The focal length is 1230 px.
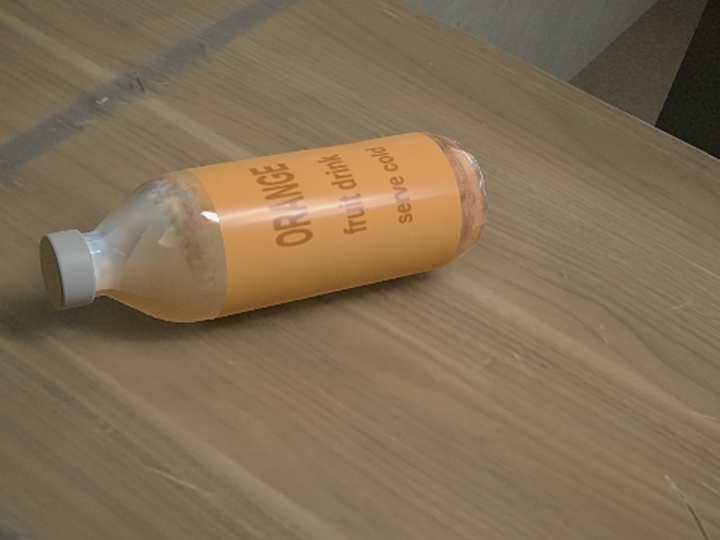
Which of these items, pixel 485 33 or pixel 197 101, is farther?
pixel 485 33

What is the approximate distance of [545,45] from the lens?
222.9 cm

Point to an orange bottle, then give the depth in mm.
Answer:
(314, 213), 550 mm

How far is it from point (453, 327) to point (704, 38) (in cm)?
48.0

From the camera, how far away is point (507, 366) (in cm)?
58.9

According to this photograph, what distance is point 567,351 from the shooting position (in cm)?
60.5

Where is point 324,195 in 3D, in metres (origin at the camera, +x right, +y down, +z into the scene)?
(-0.016, -0.033, 0.555)

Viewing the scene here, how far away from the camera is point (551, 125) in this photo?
29.65 inches

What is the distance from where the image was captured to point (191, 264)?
1.724 ft

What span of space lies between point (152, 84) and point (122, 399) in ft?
0.79

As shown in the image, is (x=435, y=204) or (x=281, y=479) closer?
(x=281, y=479)

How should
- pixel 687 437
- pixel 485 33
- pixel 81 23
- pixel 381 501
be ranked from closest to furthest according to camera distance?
pixel 381 501, pixel 687 437, pixel 81 23, pixel 485 33

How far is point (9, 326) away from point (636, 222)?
34.9 centimetres

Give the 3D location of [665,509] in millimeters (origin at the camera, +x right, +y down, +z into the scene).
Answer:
(134, 105, 542)

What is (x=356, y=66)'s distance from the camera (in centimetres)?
76.0

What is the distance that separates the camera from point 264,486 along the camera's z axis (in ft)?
1.67

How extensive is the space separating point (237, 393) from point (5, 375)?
0.327ft

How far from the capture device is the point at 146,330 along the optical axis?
0.56 metres
